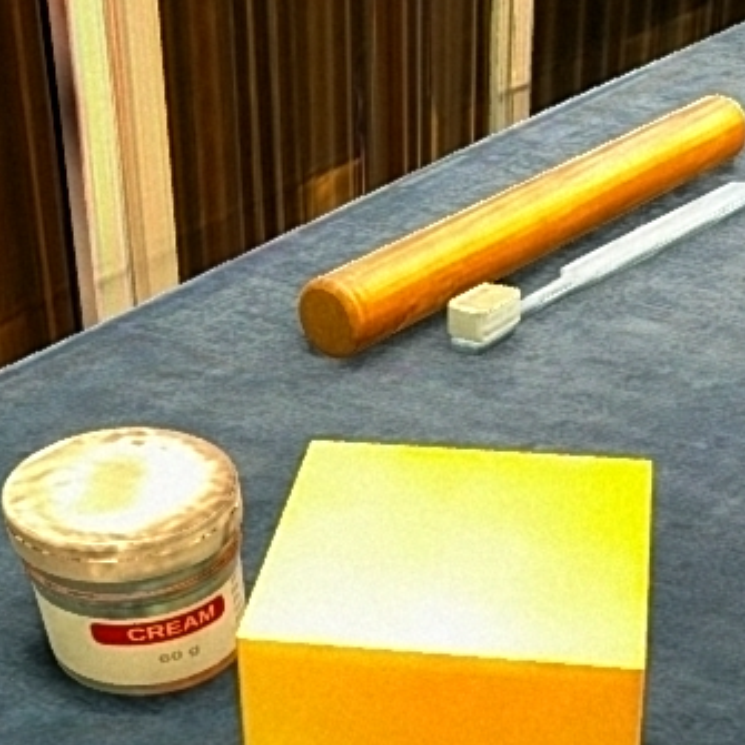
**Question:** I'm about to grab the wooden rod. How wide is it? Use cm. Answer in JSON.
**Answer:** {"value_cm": 2.6}

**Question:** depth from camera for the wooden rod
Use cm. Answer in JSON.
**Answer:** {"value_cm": 63.2}

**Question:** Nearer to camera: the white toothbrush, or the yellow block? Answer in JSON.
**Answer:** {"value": "yellow block"}

